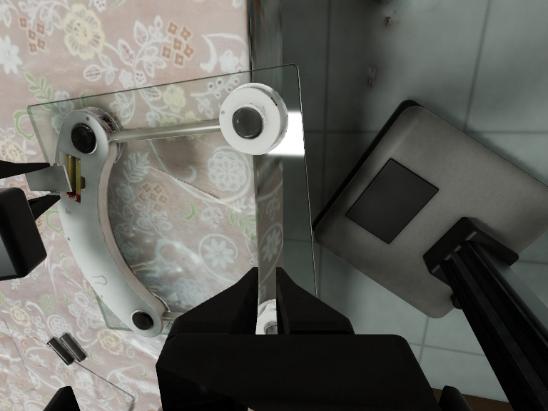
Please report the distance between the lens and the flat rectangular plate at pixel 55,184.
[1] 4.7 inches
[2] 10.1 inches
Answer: [2] 10.1 inches
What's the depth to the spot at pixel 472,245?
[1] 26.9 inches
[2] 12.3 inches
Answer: [1] 26.9 inches
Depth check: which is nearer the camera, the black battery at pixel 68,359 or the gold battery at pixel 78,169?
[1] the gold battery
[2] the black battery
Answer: [1] the gold battery
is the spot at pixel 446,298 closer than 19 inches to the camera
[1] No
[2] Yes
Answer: [1] No
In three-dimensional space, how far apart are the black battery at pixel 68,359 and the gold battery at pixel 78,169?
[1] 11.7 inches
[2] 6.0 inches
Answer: [1] 11.7 inches
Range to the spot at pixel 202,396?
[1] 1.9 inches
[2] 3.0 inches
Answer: [2] 3.0 inches
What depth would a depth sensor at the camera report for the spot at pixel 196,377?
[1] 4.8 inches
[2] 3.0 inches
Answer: [2] 3.0 inches
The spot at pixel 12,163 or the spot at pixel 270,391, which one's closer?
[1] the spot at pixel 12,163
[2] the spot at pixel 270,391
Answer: [2] the spot at pixel 270,391
